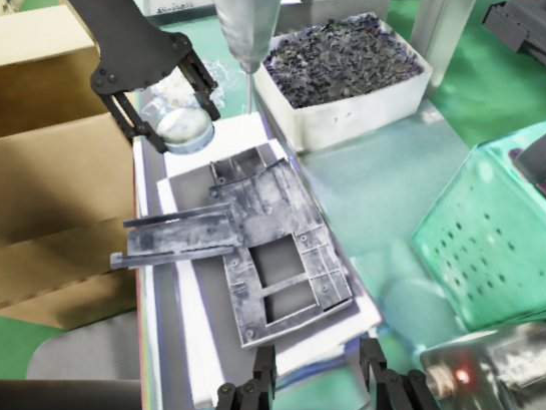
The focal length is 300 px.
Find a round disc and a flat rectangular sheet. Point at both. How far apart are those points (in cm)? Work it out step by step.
Round disc: pixel (184, 122), depth ≈ 28.7 cm
Flat rectangular sheet: pixel (170, 396), depth ≈ 24.1 cm
Offset in the image plane ≈ 23.1 cm
Depth offset = 28.7 − 24.1 = 4.6 cm
Total distance = √(offset in the image plane² + depth offset²) = √(23.1² + 4.6²) = 23.6 cm
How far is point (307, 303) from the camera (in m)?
0.27
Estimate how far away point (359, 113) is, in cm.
34.8
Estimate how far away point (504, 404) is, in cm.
16.0
